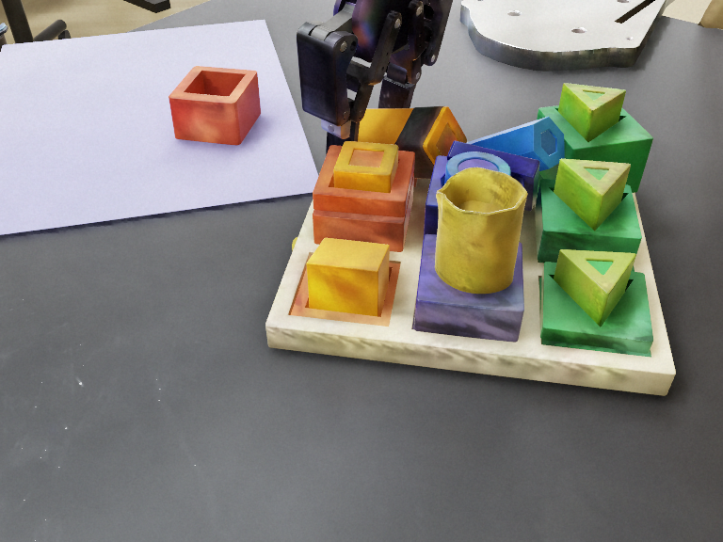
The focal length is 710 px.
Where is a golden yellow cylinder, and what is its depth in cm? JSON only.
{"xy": [474, 200], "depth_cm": 36.6}
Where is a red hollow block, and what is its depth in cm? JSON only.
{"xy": [216, 103], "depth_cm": 52.9}
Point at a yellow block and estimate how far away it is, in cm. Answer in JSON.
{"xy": [374, 172], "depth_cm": 41.0}
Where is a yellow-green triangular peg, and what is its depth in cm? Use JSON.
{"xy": [599, 111], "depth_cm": 43.9}
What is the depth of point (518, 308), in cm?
35.6
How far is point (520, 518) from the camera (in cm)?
31.2
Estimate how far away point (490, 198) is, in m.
0.364
